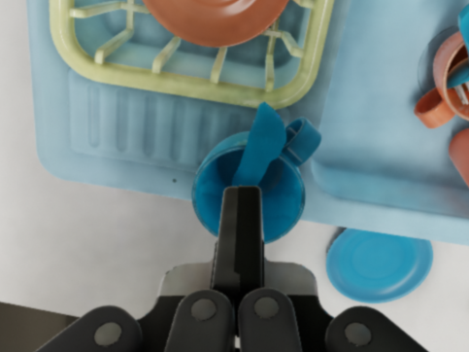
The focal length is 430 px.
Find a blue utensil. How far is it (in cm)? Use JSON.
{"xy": [262, 129], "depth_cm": 18.6}
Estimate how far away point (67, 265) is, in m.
0.422
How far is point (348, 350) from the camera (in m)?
0.082
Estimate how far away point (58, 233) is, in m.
0.405
